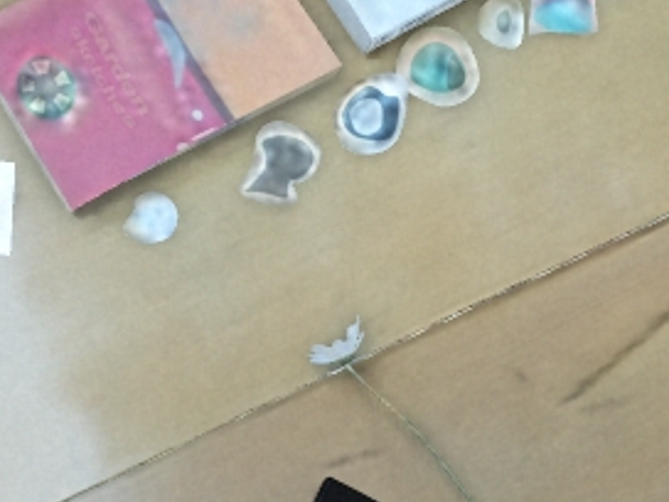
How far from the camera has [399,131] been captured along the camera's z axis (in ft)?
3.327

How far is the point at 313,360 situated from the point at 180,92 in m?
0.219

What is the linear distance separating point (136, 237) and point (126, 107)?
95 millimetres

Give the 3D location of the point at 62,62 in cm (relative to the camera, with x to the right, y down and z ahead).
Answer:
(-19.5, -13.6, 97.3)

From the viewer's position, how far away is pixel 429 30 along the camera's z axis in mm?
1034

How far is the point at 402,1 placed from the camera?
1.003 metres

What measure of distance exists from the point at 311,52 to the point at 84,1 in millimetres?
168

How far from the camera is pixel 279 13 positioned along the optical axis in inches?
39.59

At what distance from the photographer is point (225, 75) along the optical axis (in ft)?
3.244

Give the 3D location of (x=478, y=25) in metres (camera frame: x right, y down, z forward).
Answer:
(0.114, -0.180, 1.041)

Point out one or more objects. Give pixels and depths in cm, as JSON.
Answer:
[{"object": "dark grey sticker", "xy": [281, 166], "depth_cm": 99.7}, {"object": "teal sticker", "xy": [434, 65], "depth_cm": 102.9}, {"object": "pink book", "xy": [84, 75], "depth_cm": 97.4}]

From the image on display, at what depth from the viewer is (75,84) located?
0.971 m

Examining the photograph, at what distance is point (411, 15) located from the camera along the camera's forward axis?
1.002m

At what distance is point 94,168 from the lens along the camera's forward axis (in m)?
0.960
